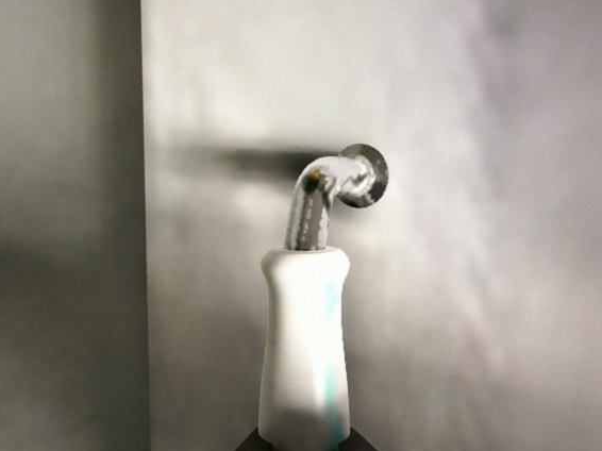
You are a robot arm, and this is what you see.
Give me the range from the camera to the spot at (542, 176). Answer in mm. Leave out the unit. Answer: 114
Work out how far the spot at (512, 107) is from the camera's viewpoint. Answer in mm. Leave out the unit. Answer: 116
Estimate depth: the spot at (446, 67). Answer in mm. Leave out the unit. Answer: 122
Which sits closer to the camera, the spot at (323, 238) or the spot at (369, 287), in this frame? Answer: spot at (323, 238)
